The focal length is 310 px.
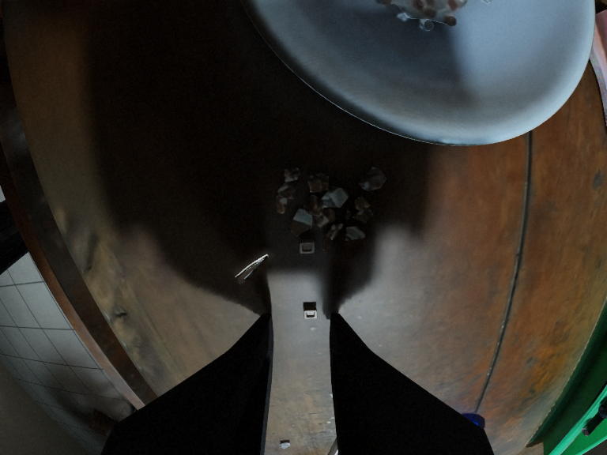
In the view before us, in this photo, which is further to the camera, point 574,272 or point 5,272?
point 5,272

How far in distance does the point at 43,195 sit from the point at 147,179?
0.558 ft

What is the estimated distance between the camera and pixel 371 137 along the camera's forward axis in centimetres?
9.1

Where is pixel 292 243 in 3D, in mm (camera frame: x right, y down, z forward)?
(-4, 6, 107)

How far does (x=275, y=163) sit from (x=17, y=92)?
11.4 centimetres

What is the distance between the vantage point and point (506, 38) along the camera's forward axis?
65mm

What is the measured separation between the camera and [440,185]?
0.318 feet

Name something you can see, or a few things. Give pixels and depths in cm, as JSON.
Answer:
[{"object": "small dark fragment", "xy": [319, 219], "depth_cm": 10.1}]

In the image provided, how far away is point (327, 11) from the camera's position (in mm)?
64

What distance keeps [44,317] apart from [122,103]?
192.8 cm

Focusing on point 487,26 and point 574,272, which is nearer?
point 487,26

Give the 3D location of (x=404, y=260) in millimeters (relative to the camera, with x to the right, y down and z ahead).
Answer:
(37, 12, 109)

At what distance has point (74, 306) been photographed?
0.647 feet

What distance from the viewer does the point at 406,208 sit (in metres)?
0.101

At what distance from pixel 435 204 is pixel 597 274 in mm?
120

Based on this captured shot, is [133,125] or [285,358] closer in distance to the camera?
[133,125]

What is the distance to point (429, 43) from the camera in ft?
0.226

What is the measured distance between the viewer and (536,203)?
0.099 m
